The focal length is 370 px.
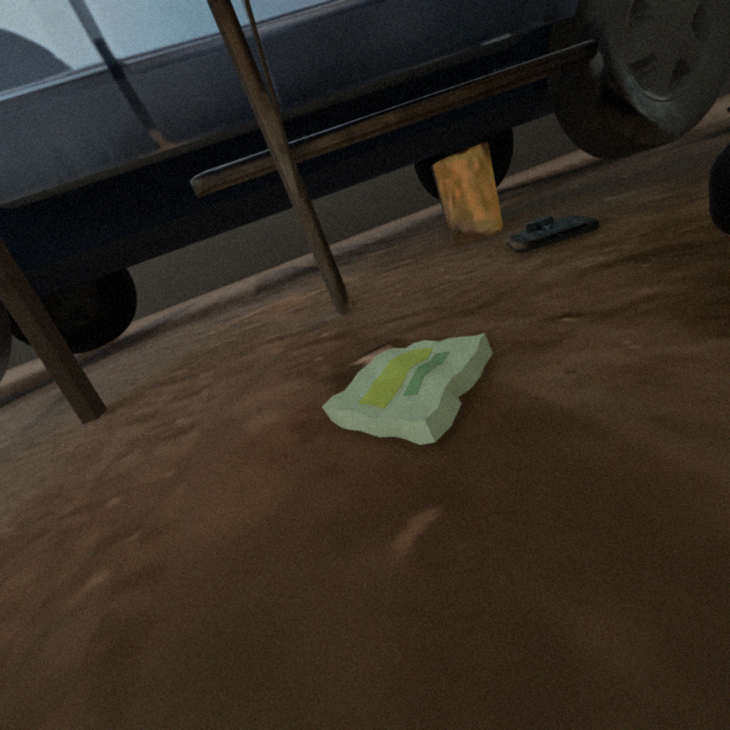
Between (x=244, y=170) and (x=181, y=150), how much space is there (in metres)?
0.403

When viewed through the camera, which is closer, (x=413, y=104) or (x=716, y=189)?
(x=716, y=189)

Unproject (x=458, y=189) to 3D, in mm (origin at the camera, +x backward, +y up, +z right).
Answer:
(-888, 424, 226)

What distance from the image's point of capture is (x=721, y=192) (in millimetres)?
243

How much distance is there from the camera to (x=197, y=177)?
42.83 inches

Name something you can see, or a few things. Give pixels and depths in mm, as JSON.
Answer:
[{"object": "dark rounded rectangular block", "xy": [567, 226], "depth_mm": 636}, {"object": "pale green wrapper", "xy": [413, 378], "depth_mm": 282}]

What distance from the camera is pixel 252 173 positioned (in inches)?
43.69

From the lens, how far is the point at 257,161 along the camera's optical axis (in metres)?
1.089

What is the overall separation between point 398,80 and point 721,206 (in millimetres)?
1562

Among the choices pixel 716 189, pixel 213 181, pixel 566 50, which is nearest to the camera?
pixel 716 189

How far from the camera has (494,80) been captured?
1.192 metres

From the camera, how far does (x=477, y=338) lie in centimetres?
30.7

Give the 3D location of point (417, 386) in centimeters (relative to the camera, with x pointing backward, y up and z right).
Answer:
(-27.1, -1.5, 3.9)

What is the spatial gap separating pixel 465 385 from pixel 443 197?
808 millimetres

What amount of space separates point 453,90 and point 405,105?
16.7cm

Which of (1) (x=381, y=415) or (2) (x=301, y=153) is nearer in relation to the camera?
(1) (x=381, y=415)

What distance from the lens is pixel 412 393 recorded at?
26.8 cm

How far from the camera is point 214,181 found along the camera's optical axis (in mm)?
1079
